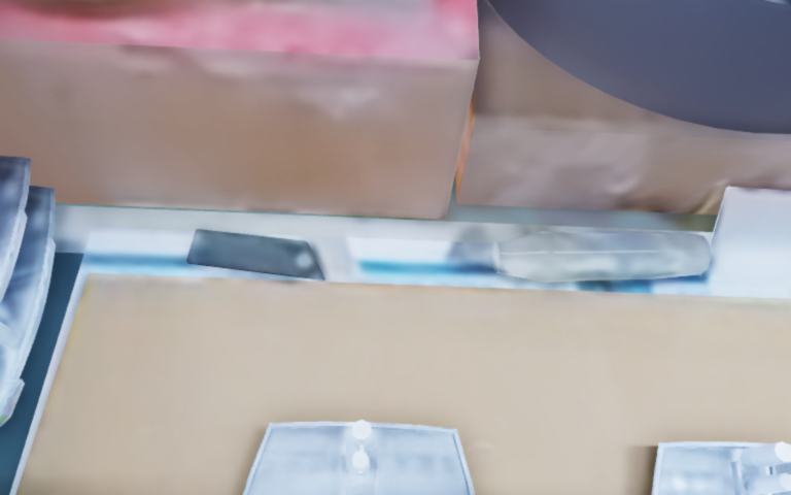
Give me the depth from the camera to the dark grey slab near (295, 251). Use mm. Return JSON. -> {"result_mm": 235}
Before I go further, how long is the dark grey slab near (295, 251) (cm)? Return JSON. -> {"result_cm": 5.2}
